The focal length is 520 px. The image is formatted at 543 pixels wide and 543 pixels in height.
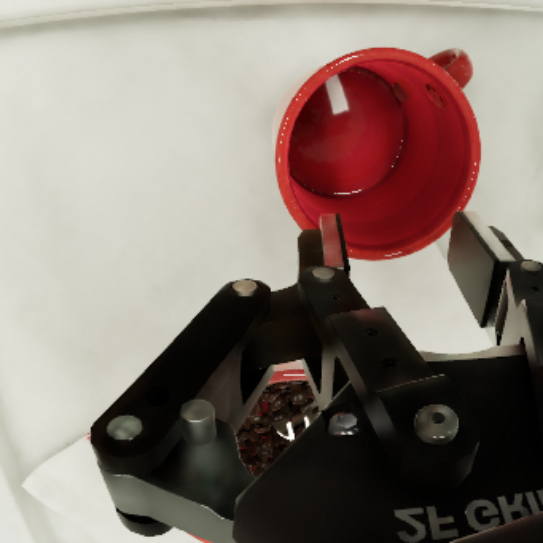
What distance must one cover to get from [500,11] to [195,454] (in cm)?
29.1

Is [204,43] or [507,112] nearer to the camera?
[204,43]

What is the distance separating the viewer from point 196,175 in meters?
0.28

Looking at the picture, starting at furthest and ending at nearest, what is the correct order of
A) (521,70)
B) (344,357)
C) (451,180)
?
(521,70) → (451,180) → (344,357)

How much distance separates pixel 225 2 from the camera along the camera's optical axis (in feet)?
0.76

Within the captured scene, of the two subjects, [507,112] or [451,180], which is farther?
[507,112]

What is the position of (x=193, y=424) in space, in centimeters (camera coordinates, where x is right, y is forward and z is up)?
(-1.3, 8.4, -2.6)

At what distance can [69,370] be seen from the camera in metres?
0.33

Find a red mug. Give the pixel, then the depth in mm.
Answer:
(390,163), 289 mm

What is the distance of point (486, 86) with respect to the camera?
278 mm

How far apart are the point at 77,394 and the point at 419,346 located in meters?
0.23

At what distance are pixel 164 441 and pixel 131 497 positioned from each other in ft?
0.04

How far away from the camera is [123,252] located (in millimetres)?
297

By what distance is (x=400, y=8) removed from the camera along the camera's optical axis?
254 mm

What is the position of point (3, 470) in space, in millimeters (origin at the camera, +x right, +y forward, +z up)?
(-191, 329, -152)

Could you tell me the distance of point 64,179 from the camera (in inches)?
10.88

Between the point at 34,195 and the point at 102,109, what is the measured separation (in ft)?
0.22

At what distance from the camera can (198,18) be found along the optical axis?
24.9 centimetres
